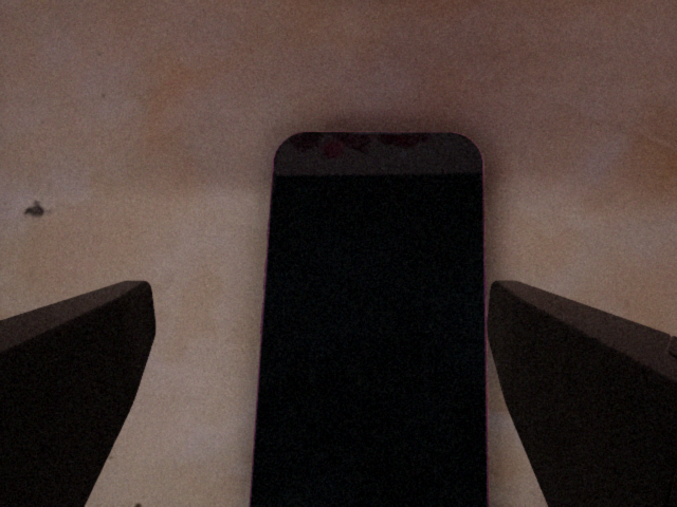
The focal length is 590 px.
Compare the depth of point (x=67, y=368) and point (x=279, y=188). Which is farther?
point (x=279, y=188)
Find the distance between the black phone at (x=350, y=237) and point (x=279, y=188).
around 2.9 centimeters
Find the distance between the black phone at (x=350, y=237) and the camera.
around 19.2 centimeters
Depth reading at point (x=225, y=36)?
around 24.2 centimeters
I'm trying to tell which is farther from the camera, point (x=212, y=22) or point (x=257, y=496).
point (x=212, y=22)
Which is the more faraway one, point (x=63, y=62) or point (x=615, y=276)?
point (x=63, y=62)
